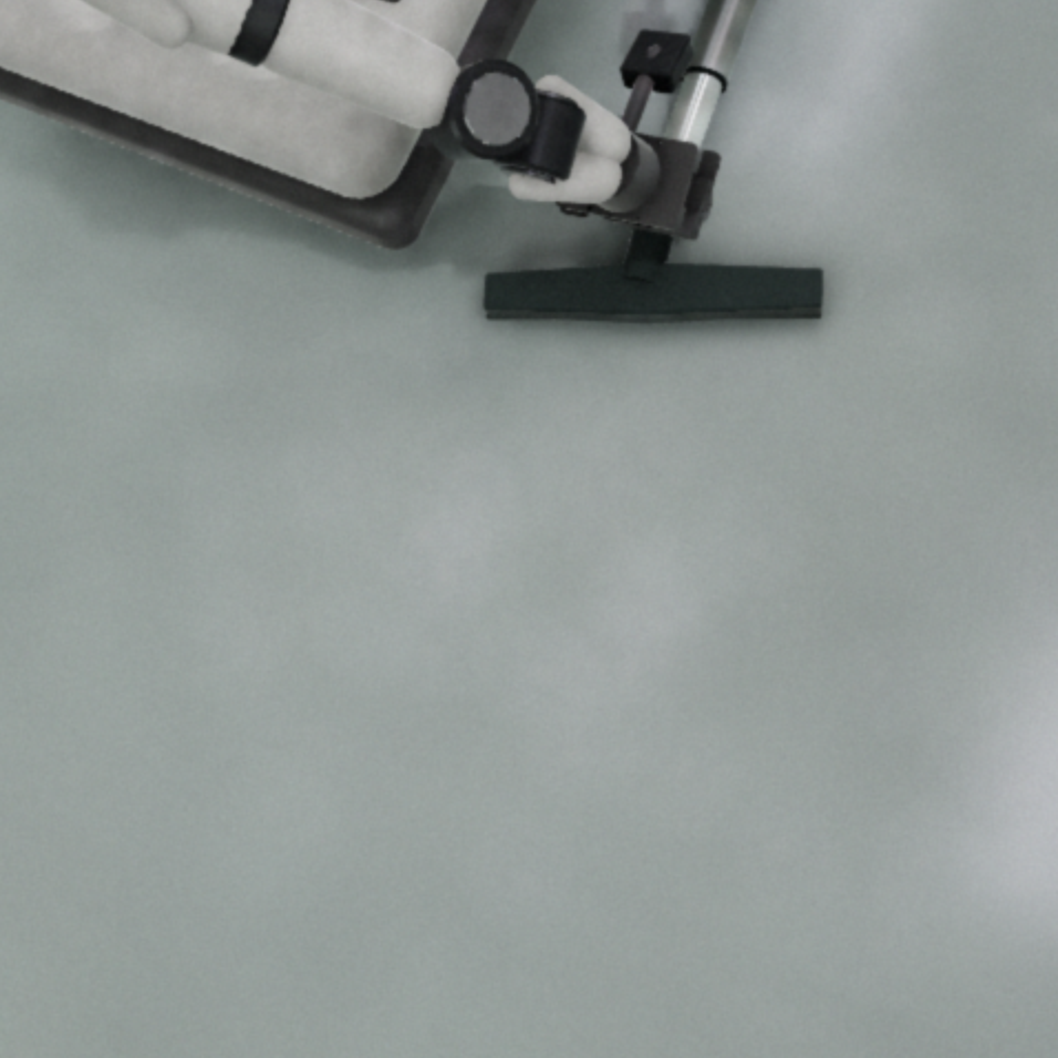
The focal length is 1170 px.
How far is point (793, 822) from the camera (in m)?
0.882
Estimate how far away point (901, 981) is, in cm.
84.1
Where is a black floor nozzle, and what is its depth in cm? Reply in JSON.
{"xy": [718, 293], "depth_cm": 95.2}
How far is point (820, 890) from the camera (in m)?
0.868
